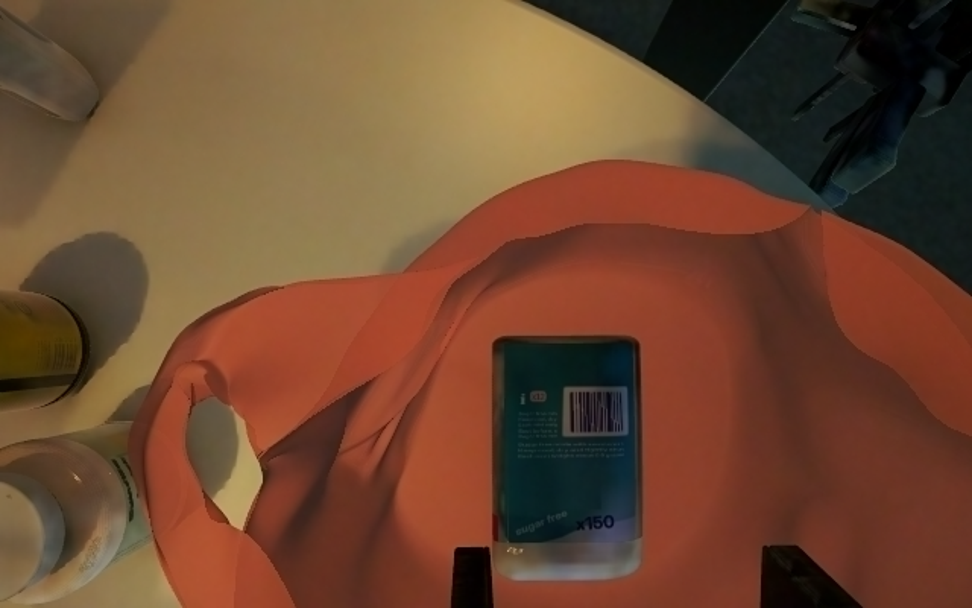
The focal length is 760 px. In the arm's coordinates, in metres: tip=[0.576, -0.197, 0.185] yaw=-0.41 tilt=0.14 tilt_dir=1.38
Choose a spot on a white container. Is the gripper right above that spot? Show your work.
White container: at (40, 73)
Spot straight below the gripper: (560, 476)
Error right in the image ≈ -0.201 m
Error up in the image ≈ 0.155 m
Image right, in the arm's axes = (cos(yaw), sin(yaw)) = (cos(-0.41), sin(-0.41)) = (0.917, -0.399)
Image up, in the arm's axes = (-sin(yaw), cos(yaw)) = (0.399, 0.917)
Move = error right × image right + error up × image up = -0.201 × (0.917, -0.399) + 0.155 × (0.399, 0.917) = (-0.122, 0.222) m
New position = tip + move = (0.576, -0.197) + (-0.122, 0.222) = (0.454, 0.025) m
Length of the move = √((-0.122)² + 0.222²) = 0.253 m
Lined up (within 0.02 m)? 0.253 ≥ 0.02, so no
